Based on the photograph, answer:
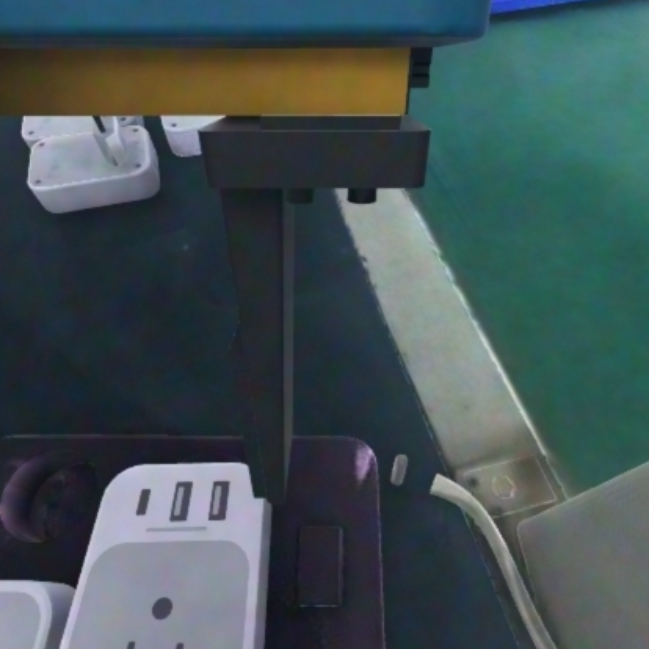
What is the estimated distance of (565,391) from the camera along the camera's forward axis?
0.243 meters

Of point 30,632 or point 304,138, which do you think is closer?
point 304,138

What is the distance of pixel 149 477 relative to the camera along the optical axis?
152 mm

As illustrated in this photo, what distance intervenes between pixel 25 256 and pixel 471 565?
0.340 meters

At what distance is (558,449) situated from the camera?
0.222 meters

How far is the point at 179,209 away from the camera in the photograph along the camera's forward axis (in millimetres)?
335

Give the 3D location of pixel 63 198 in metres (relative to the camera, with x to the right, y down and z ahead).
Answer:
(-0.183, -0.083, 0.325)

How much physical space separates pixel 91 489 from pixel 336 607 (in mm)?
125

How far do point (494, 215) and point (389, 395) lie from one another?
175mm

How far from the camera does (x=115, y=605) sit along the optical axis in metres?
0.122

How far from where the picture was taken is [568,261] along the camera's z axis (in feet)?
0.993

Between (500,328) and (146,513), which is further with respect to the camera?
(500,328)

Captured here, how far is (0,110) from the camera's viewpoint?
54 millimetres

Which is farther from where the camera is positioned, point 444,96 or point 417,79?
point 444,96

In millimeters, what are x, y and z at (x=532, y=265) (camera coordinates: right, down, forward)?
(144, -36, 301)

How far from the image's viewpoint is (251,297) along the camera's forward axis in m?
0.070

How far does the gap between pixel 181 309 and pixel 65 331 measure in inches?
2.81

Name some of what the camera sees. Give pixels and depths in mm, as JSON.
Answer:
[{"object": "white adapter", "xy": [203, 618], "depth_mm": 119}]
